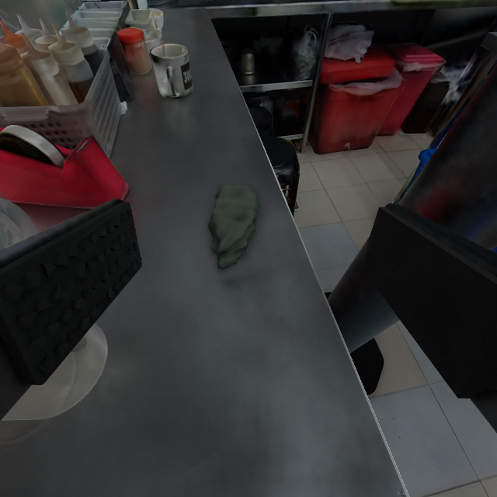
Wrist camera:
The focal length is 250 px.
- point (484, 140) distance from fingertips: 35.9cm
- remaining stroke from the jaw tips to point (116, 185): 33.4cm
- TCP to point (106, 196) along tool axis: 31.3cm
- point (106, 196) left/right from fingers: Left by 24.2cm
